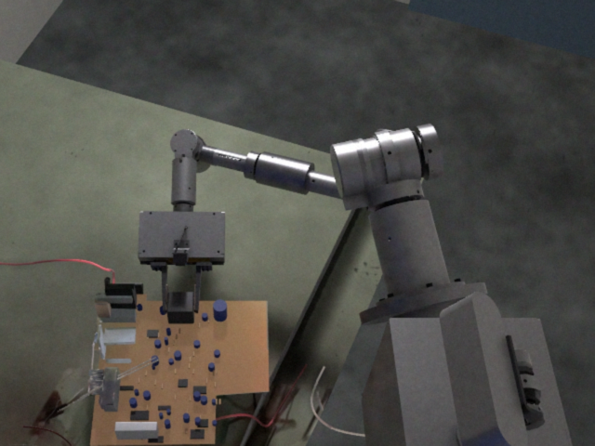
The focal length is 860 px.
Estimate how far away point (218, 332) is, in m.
1.499
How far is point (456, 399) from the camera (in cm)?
77.5
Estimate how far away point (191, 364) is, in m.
1.461
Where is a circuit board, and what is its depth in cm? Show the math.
Position in the image: (234, 359)
Edge pixels: (99, 361), (268, 361)
Size in pixels = 268 - 99 = 169 px
True size: about 28.4 cm
Distance from the camera = focal length * true size / size in pixels = 860 * 28.4 / 169 = 144.5 cm
